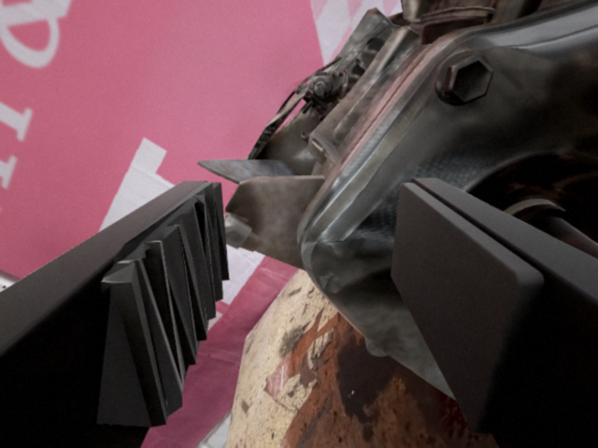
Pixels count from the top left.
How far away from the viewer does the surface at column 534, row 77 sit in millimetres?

87 millimeters

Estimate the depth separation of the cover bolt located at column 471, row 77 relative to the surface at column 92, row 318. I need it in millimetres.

52 millimeters

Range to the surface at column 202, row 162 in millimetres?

158 millimeters

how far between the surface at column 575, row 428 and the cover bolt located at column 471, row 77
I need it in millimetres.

86 millimeters

